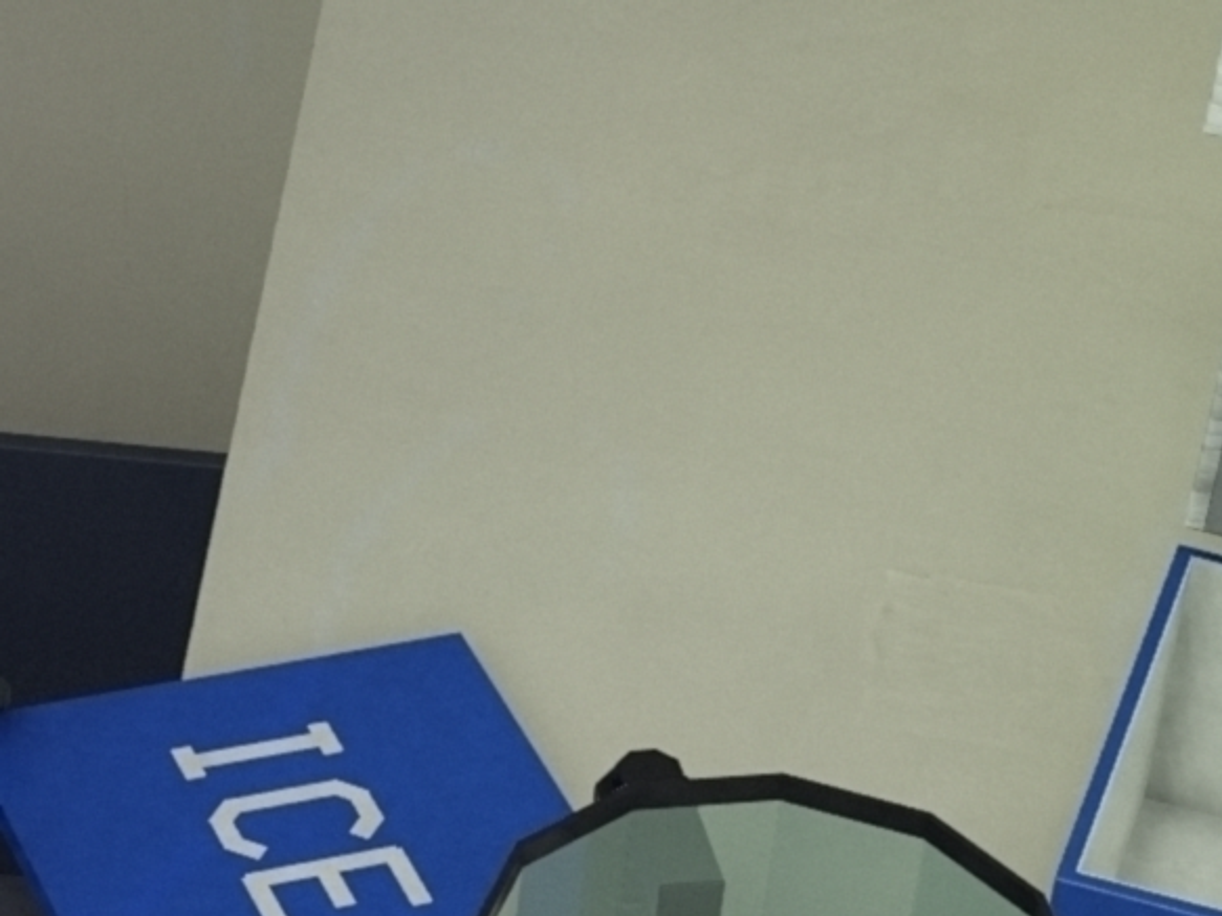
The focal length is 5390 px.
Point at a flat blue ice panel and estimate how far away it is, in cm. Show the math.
Position in the image: (239, 816)
Endpoints: (29, 886), (555, 781)
Size in pixels = sqrt((555 - 29)^2 + (886 - 781)^2) = 536 px
Physical size ≈ 11.3 cm
Distance from the camera = focal length * physical size / size in pixels = 5390 * 11.3 / 536 = 113.6 cm
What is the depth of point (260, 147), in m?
2.09
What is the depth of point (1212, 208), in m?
1.33
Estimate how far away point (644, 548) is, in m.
1.20
